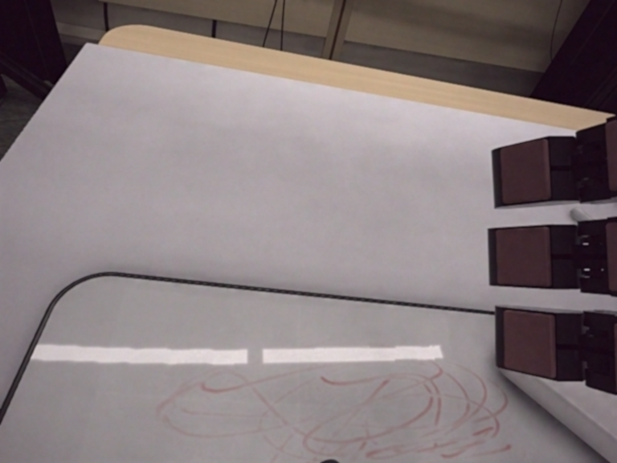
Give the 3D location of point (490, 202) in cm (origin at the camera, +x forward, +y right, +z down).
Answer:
(38.1, 17.6, -2.8)

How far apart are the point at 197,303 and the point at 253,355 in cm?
4.9

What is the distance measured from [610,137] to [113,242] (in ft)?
0.910

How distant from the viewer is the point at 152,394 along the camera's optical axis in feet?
0.691

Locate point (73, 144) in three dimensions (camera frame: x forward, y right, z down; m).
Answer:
(0.322, -0.192, -0.071)

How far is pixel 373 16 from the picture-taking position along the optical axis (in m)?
1.563

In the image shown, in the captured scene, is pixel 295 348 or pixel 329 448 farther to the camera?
pixel 295 348

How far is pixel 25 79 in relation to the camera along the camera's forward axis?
1237 millimetres

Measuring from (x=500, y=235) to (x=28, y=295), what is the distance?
263 millimetres

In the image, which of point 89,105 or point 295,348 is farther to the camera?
point 89,105

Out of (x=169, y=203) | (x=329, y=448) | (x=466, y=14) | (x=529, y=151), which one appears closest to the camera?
(x=529, y=151)

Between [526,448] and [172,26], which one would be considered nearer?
[526,448]

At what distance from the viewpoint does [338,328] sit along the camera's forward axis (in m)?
0.257

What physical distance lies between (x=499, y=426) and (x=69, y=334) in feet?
0.841

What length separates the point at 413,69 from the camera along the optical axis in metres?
1.765

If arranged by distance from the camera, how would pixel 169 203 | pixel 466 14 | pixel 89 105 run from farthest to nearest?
pixel 466 14, pixel 89 105, pixel 169 203

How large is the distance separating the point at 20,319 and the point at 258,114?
10.42 inches

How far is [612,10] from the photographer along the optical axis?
1.375 m

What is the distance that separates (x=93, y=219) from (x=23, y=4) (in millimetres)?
1317

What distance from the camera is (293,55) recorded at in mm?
530

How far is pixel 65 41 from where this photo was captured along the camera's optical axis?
1.571 meters

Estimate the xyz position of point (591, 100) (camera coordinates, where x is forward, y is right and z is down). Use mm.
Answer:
(1347, 967, -446)

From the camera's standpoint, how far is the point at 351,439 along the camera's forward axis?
21.6 cm
